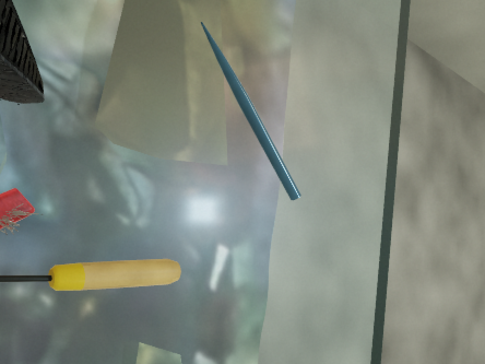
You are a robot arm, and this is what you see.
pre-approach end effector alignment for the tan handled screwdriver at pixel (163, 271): Right 21 millimetres; down 17 millimetres
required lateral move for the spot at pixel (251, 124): Right
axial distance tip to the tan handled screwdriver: 58 millimetres
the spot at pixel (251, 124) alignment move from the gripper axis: Right 59 millimetres; up 67 millimetres
